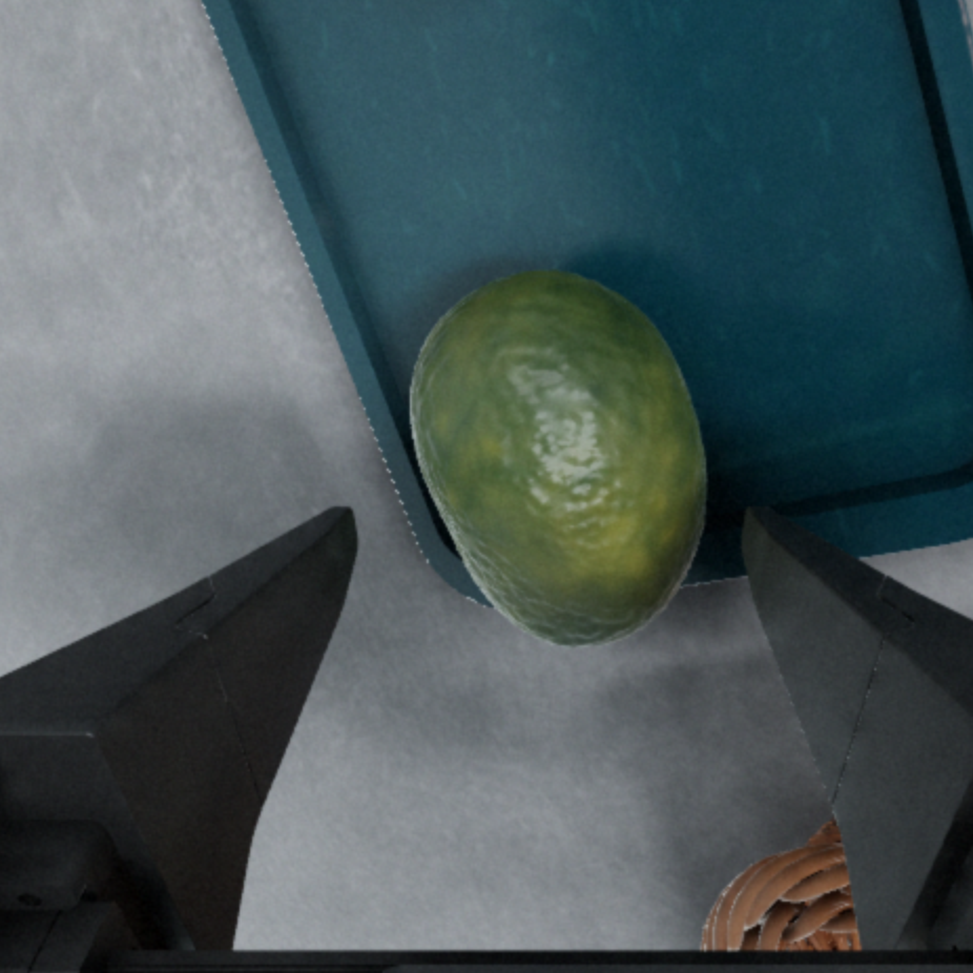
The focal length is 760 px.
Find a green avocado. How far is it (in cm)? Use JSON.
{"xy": [497, 404], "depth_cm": 14.0}
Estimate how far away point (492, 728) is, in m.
0.25
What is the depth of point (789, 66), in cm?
16.4
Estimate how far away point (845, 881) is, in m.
0.15
